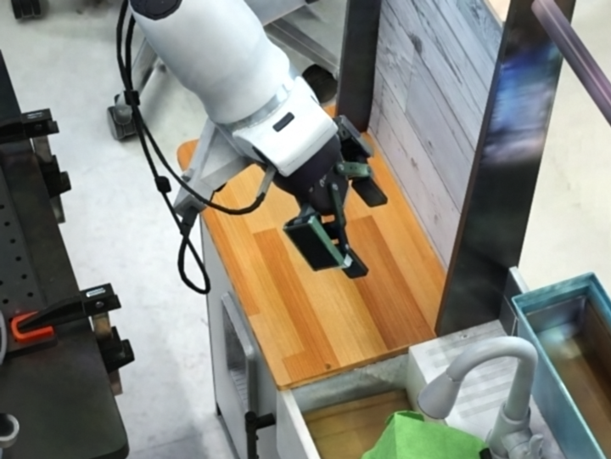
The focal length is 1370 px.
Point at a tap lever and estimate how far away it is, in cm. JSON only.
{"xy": [529, 452], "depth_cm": 145.3}
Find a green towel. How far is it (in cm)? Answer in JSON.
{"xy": [406, 453], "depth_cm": 148.9}
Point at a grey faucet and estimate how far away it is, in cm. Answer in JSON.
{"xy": [432, 398], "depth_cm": 138.7}
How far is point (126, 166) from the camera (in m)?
2.491
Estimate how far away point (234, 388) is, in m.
1.880
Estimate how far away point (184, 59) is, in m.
1.140
